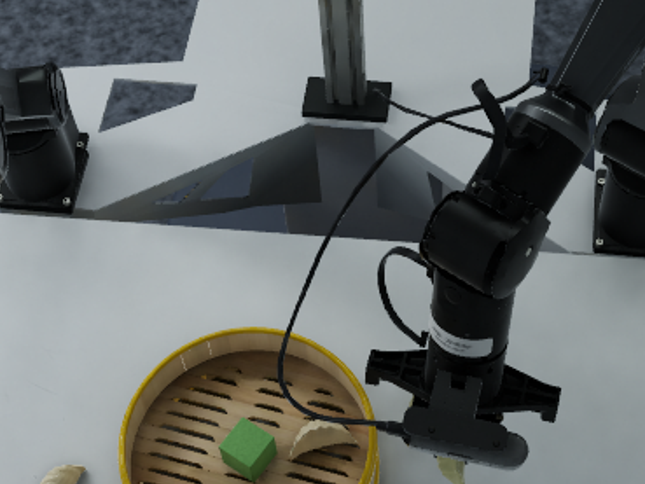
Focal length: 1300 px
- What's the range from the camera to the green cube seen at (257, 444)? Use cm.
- roughly 108.5 cm
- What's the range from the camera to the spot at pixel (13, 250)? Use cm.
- roughly 127.8 cm
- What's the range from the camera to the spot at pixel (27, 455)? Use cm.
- roughly 115.6 cm
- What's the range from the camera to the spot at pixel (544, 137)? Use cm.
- roughly 84.6 cm
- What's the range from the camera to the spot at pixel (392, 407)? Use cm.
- roughly 116.1 cm
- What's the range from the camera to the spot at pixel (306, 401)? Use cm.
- roughly 114.2 cm
